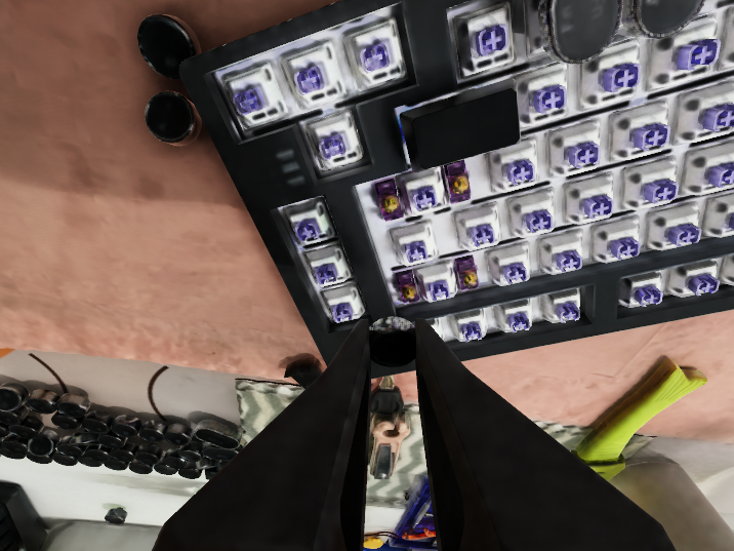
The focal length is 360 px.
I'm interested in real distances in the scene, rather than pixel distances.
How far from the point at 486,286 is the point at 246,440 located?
0.206 m

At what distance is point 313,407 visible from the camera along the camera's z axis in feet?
0.217

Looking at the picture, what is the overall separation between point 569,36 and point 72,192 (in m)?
0.181

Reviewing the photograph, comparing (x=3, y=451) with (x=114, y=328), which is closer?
(x=114, y=328)

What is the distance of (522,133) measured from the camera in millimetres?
116

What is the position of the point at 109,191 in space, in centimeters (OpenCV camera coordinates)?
(-10.4, -3.4, 14.8)

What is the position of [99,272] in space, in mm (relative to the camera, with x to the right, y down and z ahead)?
(-125, -1, 172)

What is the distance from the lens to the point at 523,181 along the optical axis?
118 millimetres

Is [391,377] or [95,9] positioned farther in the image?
[391,377]

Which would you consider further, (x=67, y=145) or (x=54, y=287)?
(x=54, y=287)

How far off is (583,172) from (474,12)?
0.204 feet

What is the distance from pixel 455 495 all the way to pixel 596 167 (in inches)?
4.15

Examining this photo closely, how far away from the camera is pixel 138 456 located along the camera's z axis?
0.835 feet

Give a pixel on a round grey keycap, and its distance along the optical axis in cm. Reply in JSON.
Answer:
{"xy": [589, 17], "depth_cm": 8.6}

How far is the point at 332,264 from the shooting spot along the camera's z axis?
13.7 cm

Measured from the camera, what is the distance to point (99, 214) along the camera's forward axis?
155 mm

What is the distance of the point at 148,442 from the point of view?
263 millimetres

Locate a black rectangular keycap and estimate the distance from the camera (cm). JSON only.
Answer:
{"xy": [438, 127], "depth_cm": 9.7}

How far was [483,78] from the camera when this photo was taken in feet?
0.353
